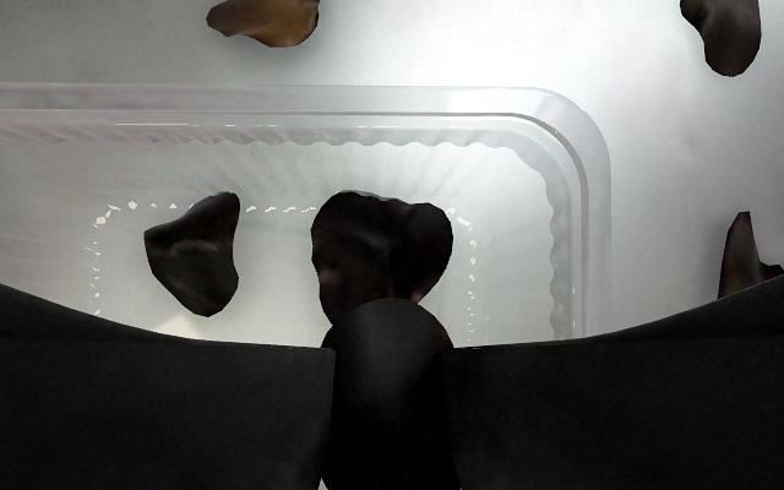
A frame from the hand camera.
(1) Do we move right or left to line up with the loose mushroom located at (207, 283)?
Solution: Left.
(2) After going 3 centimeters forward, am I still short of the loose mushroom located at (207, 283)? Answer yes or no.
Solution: No.
